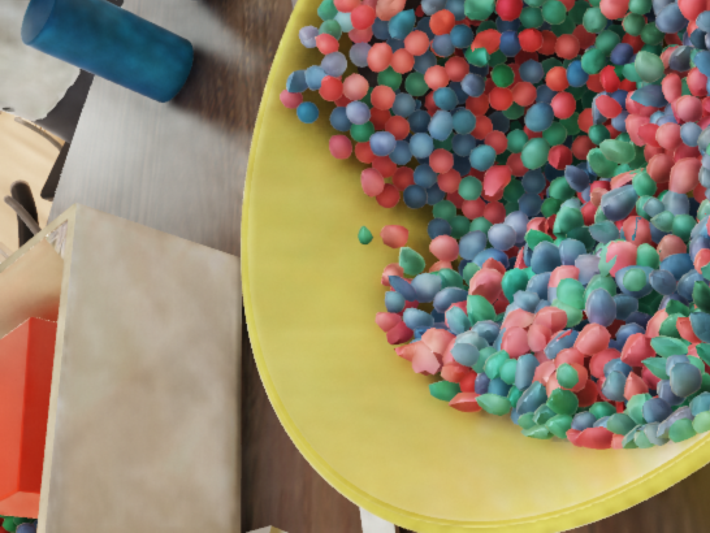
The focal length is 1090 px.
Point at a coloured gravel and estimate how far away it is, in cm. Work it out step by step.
Position in the image: (527, 368)
Edges: (478, 412), (539, 299)
Size in the image = √((539 - 478)² + (412 - 299)²) = 128 px
Actual size ≈ 2.8 cm
Depth = focal length × actual size / size in the image = 1090 × 2.8 / 128 = 23.8 cm
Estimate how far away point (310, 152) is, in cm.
26.9
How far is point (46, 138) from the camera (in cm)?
117.7
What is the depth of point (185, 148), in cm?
43.4
